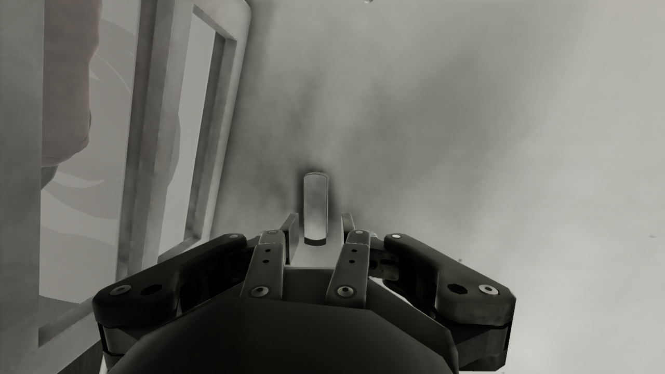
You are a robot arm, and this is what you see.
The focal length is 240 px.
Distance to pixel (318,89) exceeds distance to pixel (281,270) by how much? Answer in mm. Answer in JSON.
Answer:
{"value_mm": 80}
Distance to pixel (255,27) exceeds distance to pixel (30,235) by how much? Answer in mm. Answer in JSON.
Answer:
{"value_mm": 84}
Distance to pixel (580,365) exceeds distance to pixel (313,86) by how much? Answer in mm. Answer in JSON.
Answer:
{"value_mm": 26}
